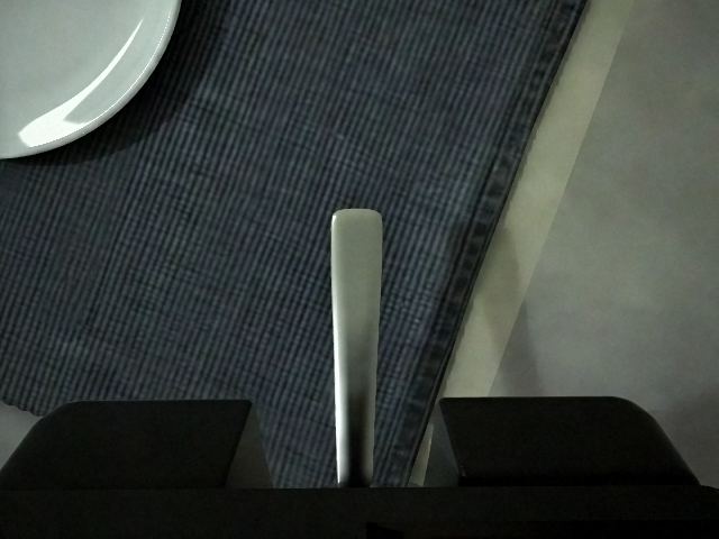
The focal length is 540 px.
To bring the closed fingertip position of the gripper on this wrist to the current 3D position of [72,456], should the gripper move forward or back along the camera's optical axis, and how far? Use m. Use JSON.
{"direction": "back", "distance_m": 0.110}

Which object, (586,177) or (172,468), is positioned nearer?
(172,468)

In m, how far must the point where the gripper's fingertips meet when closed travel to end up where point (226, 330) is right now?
0.083

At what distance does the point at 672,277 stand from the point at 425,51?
0.128 m

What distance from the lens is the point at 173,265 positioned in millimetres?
208

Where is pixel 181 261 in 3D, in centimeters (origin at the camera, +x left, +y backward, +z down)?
(6.8, -20.8, -0.3)

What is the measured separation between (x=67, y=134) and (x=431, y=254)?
0.139 m

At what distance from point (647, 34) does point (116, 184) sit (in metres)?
0.212

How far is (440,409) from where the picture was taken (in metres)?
0.050

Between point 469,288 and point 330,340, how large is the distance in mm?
56

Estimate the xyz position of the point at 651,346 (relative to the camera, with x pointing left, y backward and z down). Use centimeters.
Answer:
(-11.1, -20.8, 2.9)

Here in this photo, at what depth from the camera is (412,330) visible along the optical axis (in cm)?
20.1

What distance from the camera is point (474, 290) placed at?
20.9 cm

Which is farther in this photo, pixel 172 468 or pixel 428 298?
pixel 428 298

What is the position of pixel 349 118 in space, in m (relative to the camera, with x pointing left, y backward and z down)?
(0.004, -0.207, -0.058)

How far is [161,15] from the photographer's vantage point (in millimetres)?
196

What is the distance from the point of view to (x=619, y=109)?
208 mm

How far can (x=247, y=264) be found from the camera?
0.681 feet

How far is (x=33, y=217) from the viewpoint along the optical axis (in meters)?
0.209

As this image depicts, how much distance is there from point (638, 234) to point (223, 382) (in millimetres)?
169

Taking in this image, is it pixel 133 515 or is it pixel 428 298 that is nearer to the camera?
pixel 133 515

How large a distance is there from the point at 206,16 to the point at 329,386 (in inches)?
5.87

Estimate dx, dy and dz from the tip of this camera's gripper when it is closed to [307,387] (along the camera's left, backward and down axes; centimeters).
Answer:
(1.8, -5.2, -1.9)

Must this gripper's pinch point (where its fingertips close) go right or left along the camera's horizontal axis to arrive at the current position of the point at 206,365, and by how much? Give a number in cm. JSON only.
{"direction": "left", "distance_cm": 5.7}

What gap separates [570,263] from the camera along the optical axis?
209mm
